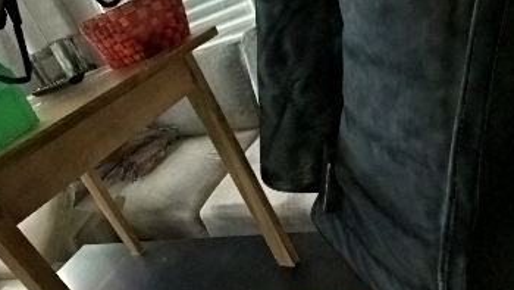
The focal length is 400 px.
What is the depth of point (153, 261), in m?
1.152
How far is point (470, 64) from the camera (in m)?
0.194
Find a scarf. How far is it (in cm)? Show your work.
Position in the image: (151, 152)
Opposite edges: (120, 179), (176, 128)
Apparent size = sqrt((176 - 120)**2 + (179 - 128)**2) = 76 px
Physical size ~ 37.0 cm
Depth = focal length * physical size / apparent size = 400 * 37.0 / 76 = 194.7 cm
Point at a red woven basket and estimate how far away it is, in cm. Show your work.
Position in the image: (151, 27)
Opposite edges: (96, 48), (184, 9)
Apparent size = sqrt((184 - 96)**2 + (48 - 9)**2) = 96 px
Physical size ~ 16.5 cm
Depth = focal length * physical size / apparent size = 400 * 16.5 / 96 = 68.8 cm
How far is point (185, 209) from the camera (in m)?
1.482
